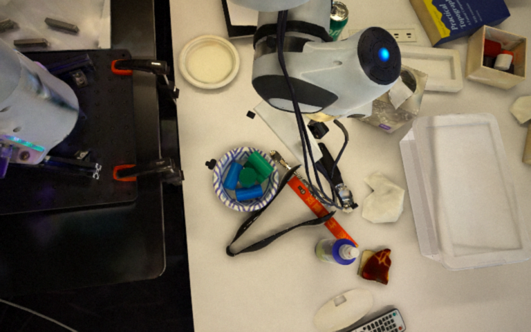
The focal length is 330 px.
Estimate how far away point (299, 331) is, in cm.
73.3
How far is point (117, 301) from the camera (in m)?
1.383
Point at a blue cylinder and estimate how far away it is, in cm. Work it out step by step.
Pixel: (234, 167)
Edges: (228, 188), (238, 163)
Apparent size = √((238 - 228)² + (188 - 163)²) = 27 px
Real size ≈ 6.3 cm
Distance from the camera = focal length · real size / apparent size = 330 · 6.3 / 27 = 77.0 cm
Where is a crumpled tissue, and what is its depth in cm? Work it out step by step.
Pixel: (375, 208)
Edges: (382, 222), (384, 177)
Apparent size = √((384 - 382)² + (222 - 177)²) = 45 px
Real size ≈ 11.0 cm
Distance from the camera = focal length · real size / apparent size = 330 · 11.0 / 45 = 80.7 cm
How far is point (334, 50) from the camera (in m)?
0.381
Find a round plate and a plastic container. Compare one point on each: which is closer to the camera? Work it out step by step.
Round plate: pixel (206, 54), depth ≈ 85.3 cm
Plastic container: pixel (485, 192), depth ≈ 72.6 cm
Comparison: 72.6 < 85.3
Answer: plastic container
